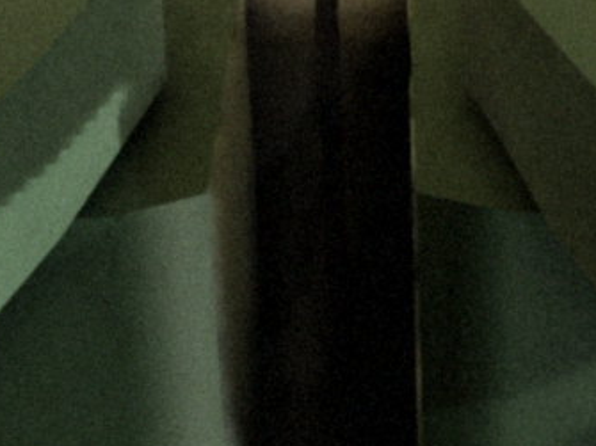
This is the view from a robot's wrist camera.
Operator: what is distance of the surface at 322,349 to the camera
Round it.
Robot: The camera is 6 centimeters from the surface at 322,349.
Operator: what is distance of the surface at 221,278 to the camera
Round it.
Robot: Maybe 5 centimeters.
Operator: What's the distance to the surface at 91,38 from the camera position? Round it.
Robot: Roughly 4 centimeters from the viewpoint.
